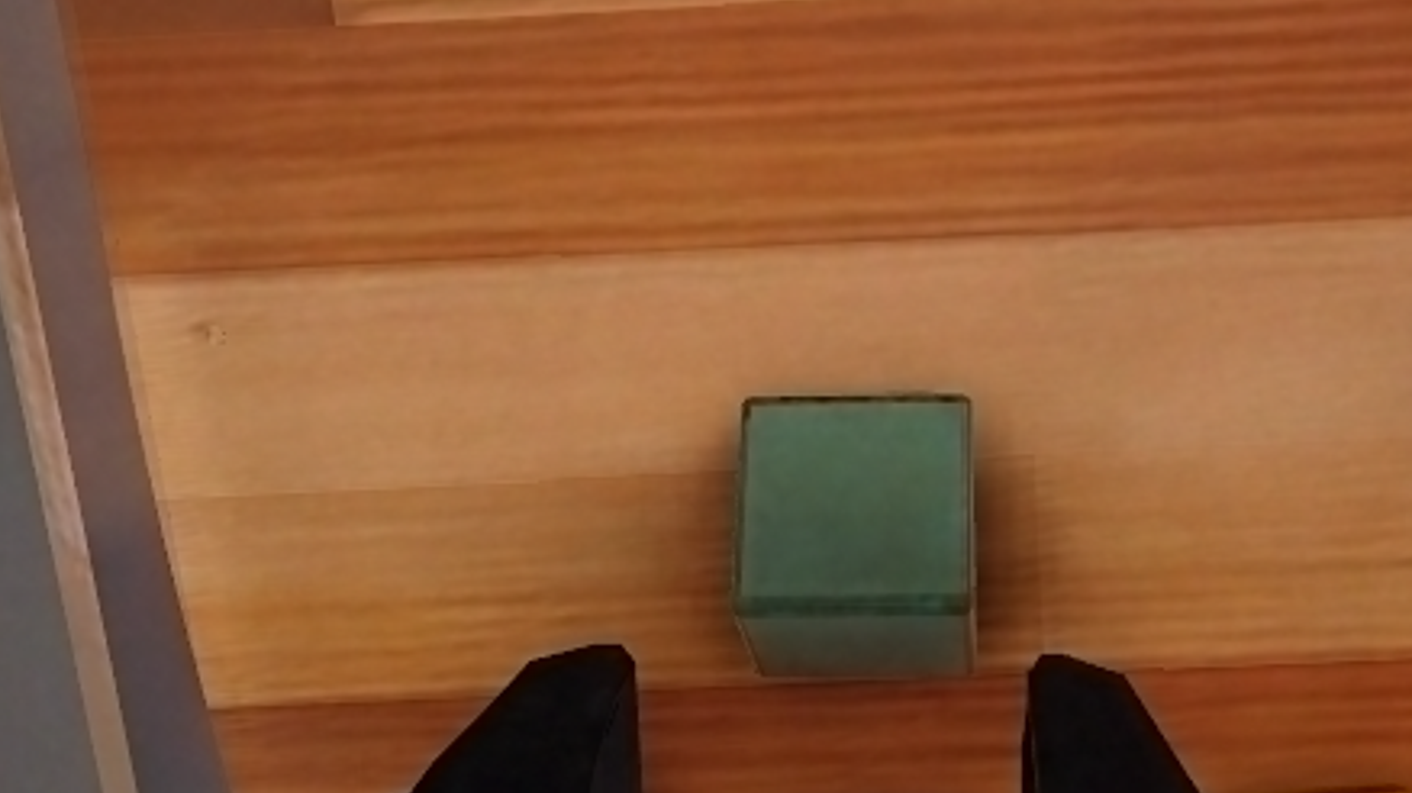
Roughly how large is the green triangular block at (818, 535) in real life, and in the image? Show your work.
Actual size ≈ 2.9 cm
Endpoints: (735, 535), (973, 535)
Apparent size = 973 − 735 = 238 px
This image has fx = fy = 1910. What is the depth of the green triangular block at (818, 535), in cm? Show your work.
Distance from the camera = focal length × actual size / apparent size = 1910 × 2.9 / 238 = 23.3 cm
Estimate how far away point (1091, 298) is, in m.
0.240
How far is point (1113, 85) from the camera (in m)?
0.231
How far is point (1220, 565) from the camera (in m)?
0.252
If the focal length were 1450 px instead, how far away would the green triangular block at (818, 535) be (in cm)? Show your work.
Distance from the camera = focal length × actual size / apparent size = 1450 × 2.9 / 238 = 17.7 cm
